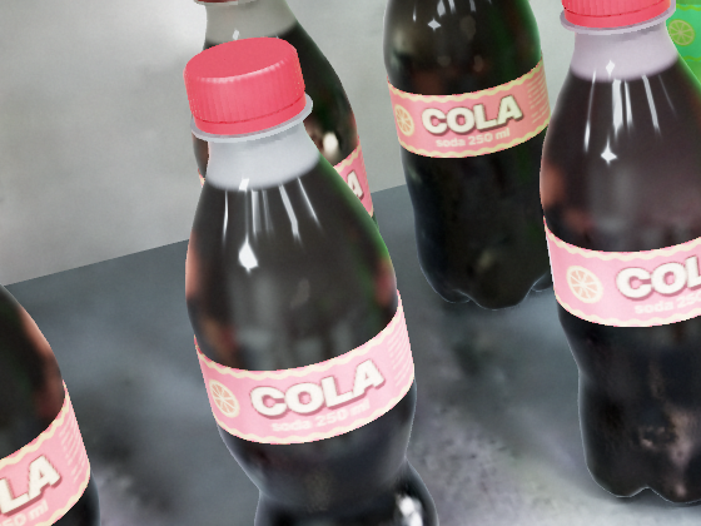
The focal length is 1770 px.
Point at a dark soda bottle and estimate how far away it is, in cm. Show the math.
Position in the image: (277, 355)
Endpoints: (189, 319), (395, 278)
Apparent span = sqrt((395 - 189)^2 + (319 - 278)^2) = 210 px
Actual span ≈ 5.6 cm
Distance = focal length * actual span / apparent span = 1770 * 5.6 / 210 = 47.2 cm
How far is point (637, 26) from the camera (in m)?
0.471
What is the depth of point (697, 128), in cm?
48.4
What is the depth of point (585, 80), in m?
0.483
